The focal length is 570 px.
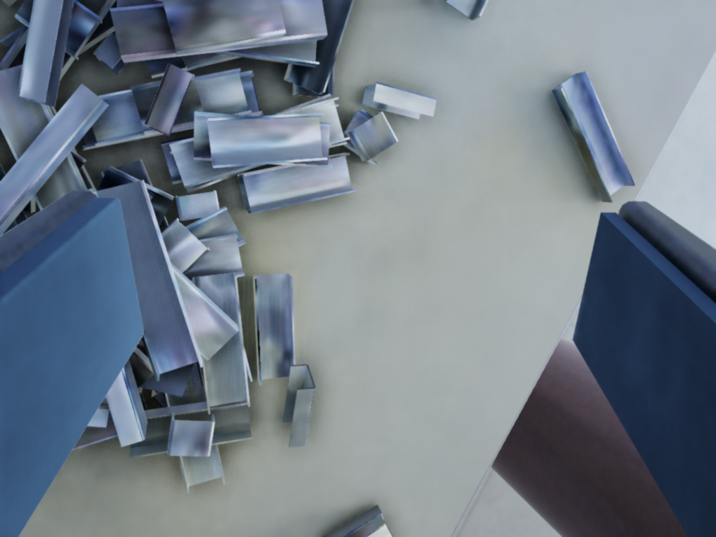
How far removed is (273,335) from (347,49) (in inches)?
3.96

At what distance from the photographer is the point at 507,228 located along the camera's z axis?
0.221 m

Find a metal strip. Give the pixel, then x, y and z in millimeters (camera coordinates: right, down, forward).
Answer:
(598,154), at (95, -45, 226)

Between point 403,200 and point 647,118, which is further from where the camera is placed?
point 647,118

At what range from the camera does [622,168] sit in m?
0.226

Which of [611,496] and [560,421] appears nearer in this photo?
[611,496]

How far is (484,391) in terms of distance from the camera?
23.0 centimetres

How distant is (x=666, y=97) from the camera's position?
0.232 meters

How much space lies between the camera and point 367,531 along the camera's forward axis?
0.212m

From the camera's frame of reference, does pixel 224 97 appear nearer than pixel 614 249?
No

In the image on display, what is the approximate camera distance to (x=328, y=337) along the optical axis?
207 mm

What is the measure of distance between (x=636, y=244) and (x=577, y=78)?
0.572 ft

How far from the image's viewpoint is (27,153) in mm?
141

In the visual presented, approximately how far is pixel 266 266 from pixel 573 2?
0.150 metres

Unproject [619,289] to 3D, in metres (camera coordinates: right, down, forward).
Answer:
(0.032, 0.003, 0.069)

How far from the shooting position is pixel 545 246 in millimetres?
227

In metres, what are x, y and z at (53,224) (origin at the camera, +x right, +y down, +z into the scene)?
(-0.035, -0.005, 0.065)

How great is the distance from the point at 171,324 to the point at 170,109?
58 mm
